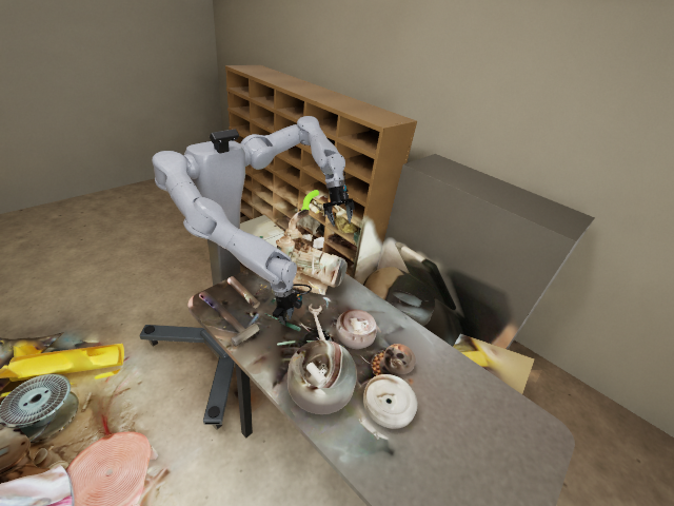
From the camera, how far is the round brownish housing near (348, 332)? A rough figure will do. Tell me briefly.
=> Approximately 127 centimeters.
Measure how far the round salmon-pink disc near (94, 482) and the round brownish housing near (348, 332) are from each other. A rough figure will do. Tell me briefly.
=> About 118 centimeters, straight-line.
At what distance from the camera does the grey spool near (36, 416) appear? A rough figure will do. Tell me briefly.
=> The camera is 155 centimeters from the grey spool near (36, 416).
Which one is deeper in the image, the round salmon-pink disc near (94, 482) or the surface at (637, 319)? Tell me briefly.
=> Farther: the surface at (637, 319)
